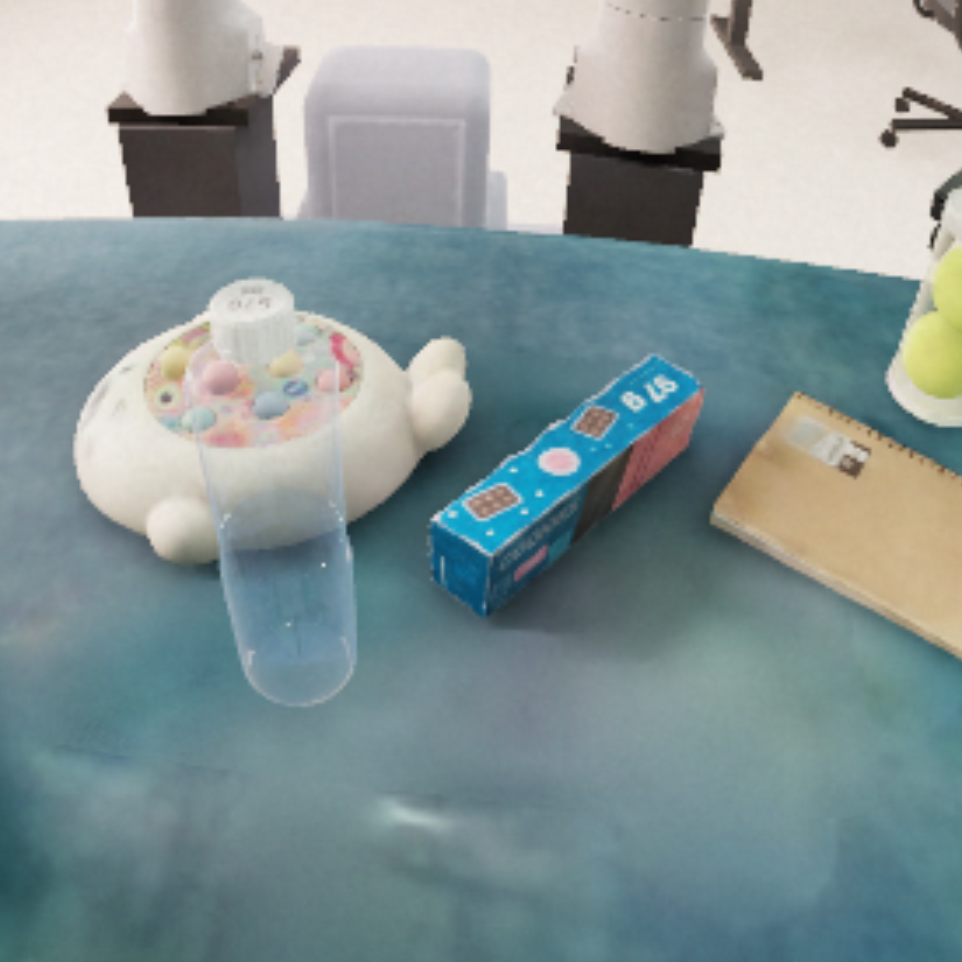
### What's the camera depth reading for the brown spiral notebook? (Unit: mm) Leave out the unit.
612

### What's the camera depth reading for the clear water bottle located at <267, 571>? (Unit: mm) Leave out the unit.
430

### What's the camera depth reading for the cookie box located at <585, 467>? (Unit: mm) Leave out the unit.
559

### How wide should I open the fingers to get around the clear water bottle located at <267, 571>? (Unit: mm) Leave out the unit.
57

